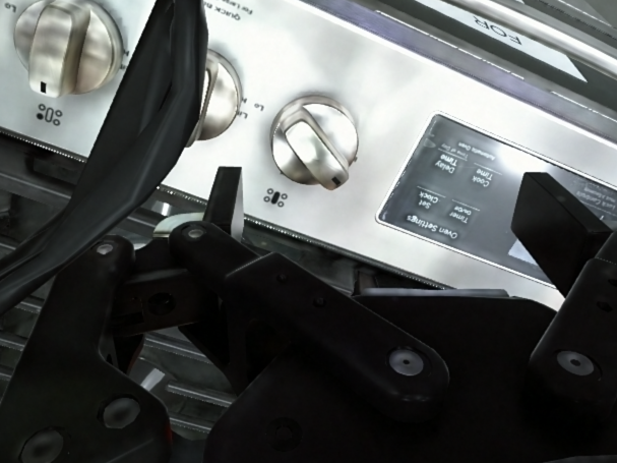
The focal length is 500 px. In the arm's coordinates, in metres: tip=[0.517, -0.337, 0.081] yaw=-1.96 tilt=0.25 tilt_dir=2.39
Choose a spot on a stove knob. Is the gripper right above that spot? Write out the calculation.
Stove knob: at (303, 132)
Spot straight below the gripper: (363, 27)
Offset right in the picture: about -0.028 m
Offset up in the picture: about -0.036 m
Picture right, in the arm's axes = (cos(yaw), sin(yaw)) = (cos(-1.96), sin(-1.96)) = (-0.379, -0.925)
Picture up, in the arm's axes = (-sin(yaw), cos(yaw)) = (0.925, -0.379)
Move = offset right * picture right + offset up * picture up = -0.028 * (-0.379, -0.925) + (-0.036) * (0.925, -0.379) = (-0.023, 0.040) m
Target = tip + move = (0.517, -0.337) + (-0.023, 0.040) = (0.494, -0.297) m
Distance to move = sqrt((-0.023)^2 + 0.040^2) = 0.046 m
Lined up (within 0.02 m)? 0.046 >= 0.02, so no
